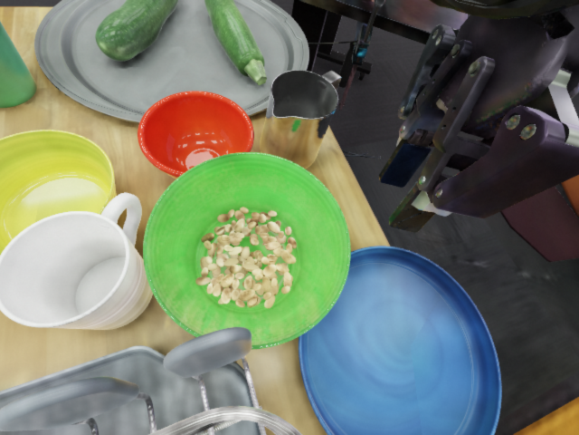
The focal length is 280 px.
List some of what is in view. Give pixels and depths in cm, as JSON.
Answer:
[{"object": "long green vegetable", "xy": [116, 36], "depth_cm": 32.8}, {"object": "silver metal pitcher", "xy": [292, 114], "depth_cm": 33.8}, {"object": "white cup", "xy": [75, 274], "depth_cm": 23.1}, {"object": "dish rack", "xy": [83, 399], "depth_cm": 11.0}]

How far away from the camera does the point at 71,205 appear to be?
10.54 inches

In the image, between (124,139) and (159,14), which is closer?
(124,139)

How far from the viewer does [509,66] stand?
0.387 feet

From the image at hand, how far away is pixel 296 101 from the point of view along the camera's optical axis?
1.050 ft

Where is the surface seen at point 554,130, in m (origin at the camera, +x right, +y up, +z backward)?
(0.091, 0.030, -0.095)

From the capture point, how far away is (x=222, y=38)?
383 millimetres

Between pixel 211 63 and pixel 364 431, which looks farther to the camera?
pixel 211 63

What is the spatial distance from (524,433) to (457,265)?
1.939 ft

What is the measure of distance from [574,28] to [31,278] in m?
0.309

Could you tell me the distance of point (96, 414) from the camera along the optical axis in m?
0.141

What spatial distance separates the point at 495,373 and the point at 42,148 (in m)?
0.462

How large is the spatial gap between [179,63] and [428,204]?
378 mm

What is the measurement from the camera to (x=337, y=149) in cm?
36.2

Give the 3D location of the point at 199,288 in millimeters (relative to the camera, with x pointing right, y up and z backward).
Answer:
(-79, -62, -242)

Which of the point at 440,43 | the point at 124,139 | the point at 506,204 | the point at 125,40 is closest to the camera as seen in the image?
the point at 506,204

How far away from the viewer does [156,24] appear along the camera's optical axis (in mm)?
377

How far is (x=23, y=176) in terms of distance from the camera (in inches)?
10.28
